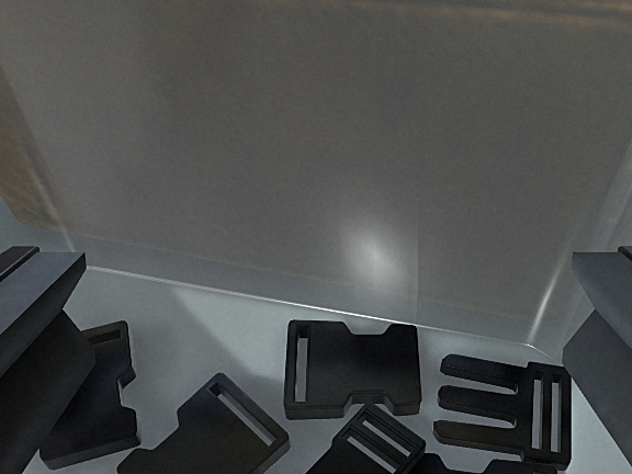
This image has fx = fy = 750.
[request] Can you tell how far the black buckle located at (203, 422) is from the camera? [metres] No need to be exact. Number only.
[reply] 0.32
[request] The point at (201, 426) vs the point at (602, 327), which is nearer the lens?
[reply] point at (602, 327)
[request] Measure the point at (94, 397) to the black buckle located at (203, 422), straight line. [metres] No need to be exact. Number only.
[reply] 0.05
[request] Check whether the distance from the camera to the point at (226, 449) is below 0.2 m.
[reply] no
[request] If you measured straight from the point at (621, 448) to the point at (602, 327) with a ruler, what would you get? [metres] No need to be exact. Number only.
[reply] 0.02
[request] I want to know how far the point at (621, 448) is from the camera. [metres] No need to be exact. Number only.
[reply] 0.10
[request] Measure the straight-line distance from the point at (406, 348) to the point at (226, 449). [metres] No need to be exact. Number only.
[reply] 0.09
